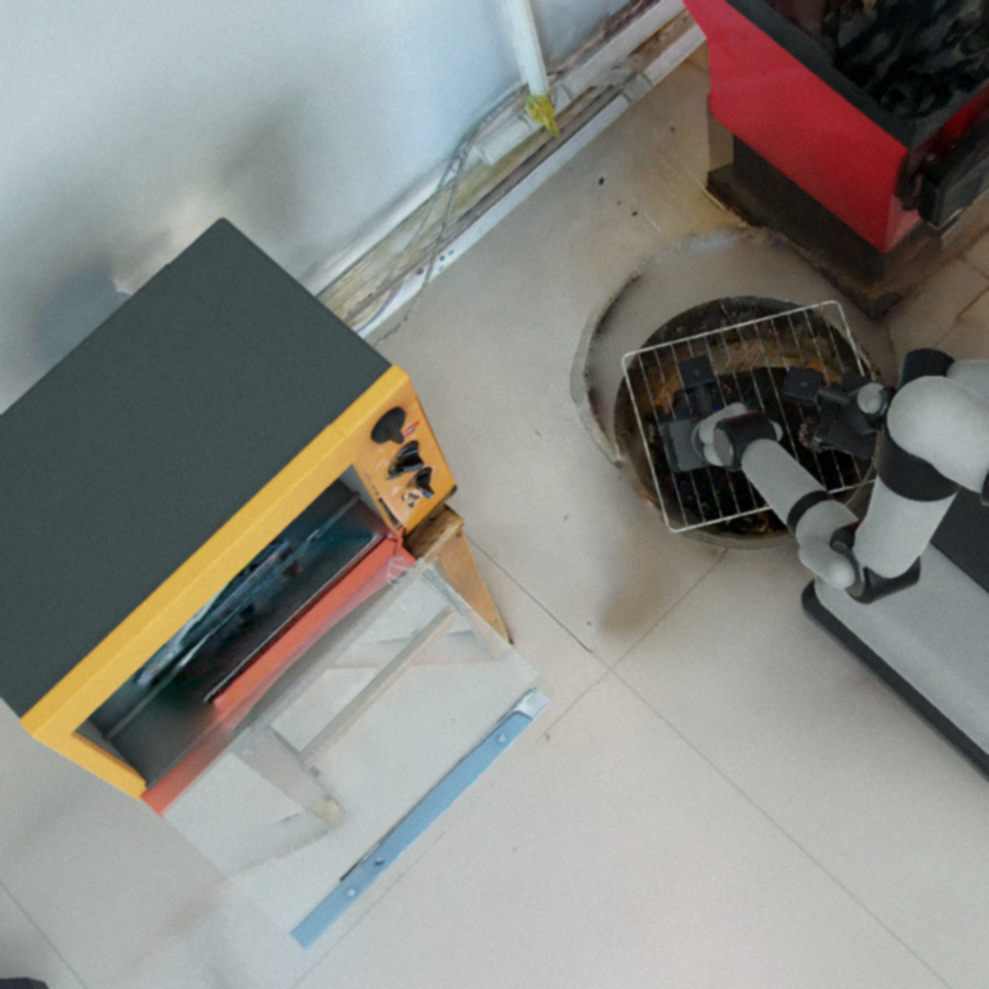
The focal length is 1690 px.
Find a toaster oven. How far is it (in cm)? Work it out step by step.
Pixel: (220, 395)
Edge pixels: (41, 378), (462, 795)
Span in the image = √((462 - 41)² + (795 - 378)²) = 593 px
Physical span ≈ 64.9 cm
Distance = focal length × physical span / span in the image = 1690 × 64.9 / 593 = 185.0 cm
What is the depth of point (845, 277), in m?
2.43
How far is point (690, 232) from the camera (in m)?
2.55
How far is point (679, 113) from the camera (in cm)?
263.2
